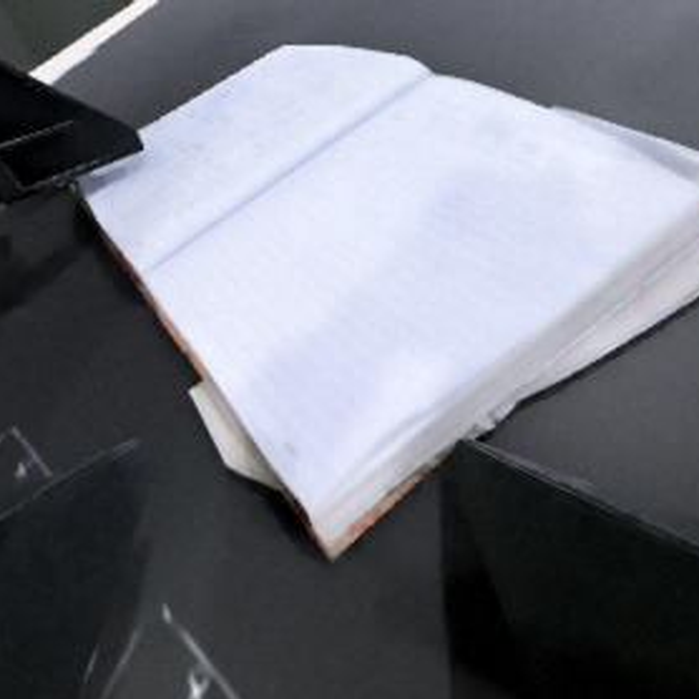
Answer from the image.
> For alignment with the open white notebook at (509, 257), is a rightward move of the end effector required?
Yes.
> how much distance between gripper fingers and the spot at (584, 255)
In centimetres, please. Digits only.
11.3
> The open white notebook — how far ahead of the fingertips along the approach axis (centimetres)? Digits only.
6.2
